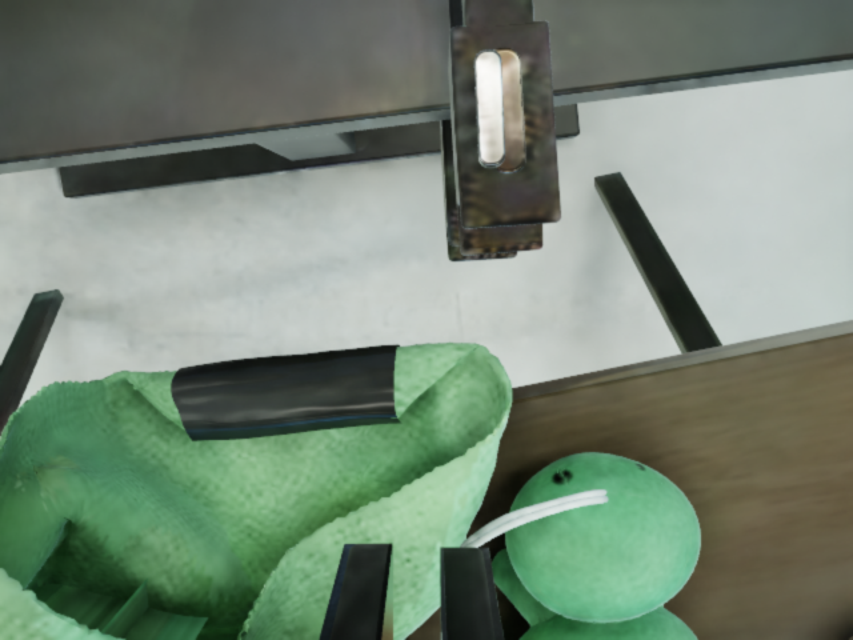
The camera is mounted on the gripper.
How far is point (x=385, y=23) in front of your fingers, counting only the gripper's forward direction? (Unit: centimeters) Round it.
6 centimeters
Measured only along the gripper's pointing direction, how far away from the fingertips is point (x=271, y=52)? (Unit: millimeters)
62 millimeters
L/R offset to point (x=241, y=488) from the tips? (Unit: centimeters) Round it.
Left by 4 centimeters
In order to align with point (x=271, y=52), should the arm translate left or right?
Left
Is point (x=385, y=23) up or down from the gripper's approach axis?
Up
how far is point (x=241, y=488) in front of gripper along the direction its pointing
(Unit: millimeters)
51 millimeters
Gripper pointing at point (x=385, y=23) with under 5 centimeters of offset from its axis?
No
